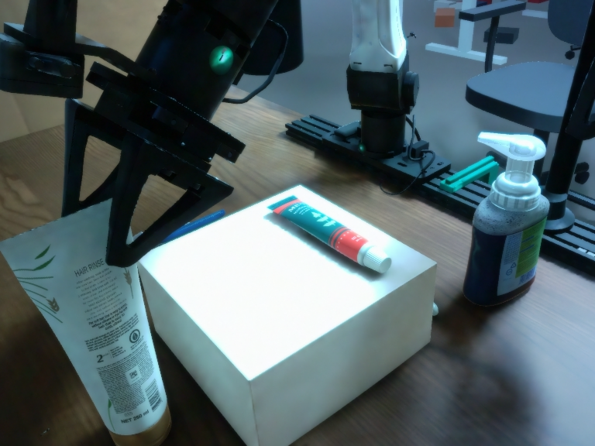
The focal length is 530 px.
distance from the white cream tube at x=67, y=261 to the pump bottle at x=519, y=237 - 37.7 cm
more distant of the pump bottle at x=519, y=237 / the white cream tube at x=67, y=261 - The pump bottle
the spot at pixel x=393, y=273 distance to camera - 43.7 cm
